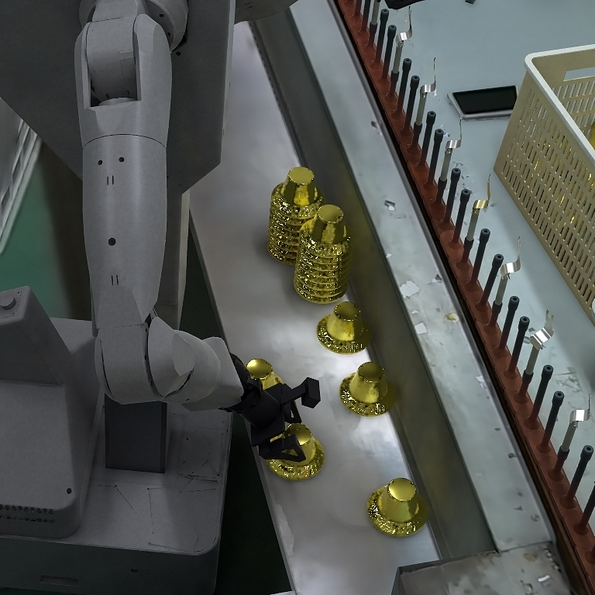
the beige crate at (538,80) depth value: 2.7 m
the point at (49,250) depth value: 3.9 m
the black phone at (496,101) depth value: 3.1 m
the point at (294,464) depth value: 2.6 m
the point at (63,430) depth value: 3.0 m
